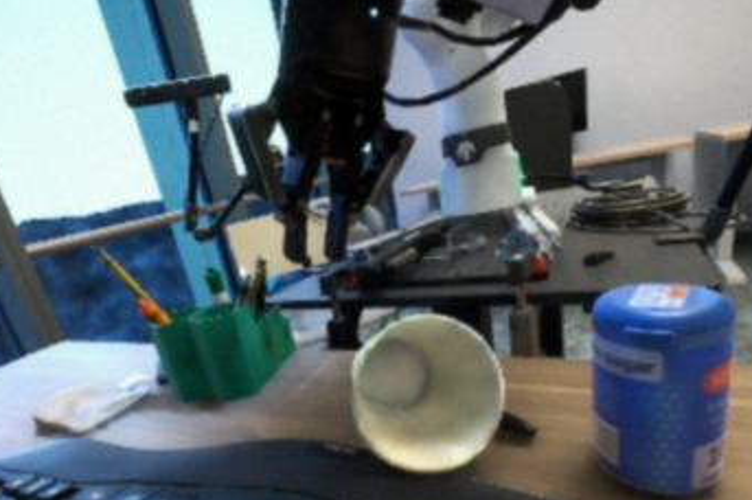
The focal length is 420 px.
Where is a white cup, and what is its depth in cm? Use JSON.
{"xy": [424, 387], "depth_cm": 34.1}
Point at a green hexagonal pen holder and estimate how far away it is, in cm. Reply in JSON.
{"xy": [255, 347], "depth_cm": 42.3}
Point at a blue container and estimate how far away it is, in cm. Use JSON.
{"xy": [687, 393], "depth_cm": 19.1}
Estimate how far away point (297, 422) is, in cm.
35.5
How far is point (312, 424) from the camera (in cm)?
34.7
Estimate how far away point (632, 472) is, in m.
0.22
